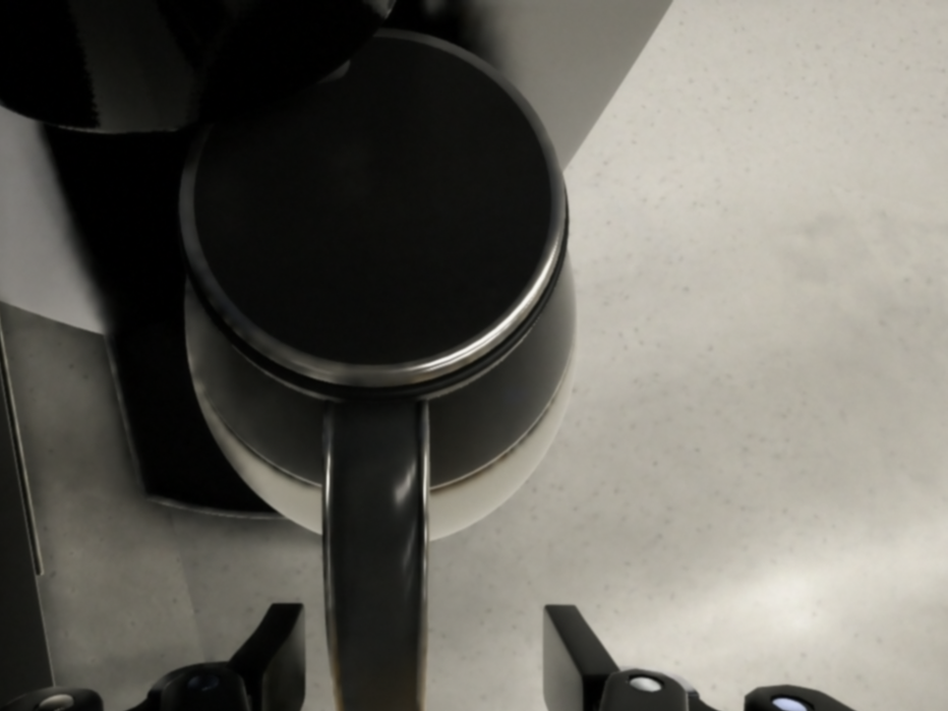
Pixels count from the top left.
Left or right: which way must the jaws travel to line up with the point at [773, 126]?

right

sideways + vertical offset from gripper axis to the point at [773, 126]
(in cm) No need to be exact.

right by 20 centimetres, up by 20 centimetres

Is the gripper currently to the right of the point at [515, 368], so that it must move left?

no

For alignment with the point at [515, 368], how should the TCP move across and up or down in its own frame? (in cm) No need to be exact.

right by 2 centimetres, up by 6 centimetres

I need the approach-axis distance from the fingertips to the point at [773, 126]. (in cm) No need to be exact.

23 centimetres

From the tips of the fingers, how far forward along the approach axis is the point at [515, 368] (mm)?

9 millimetres

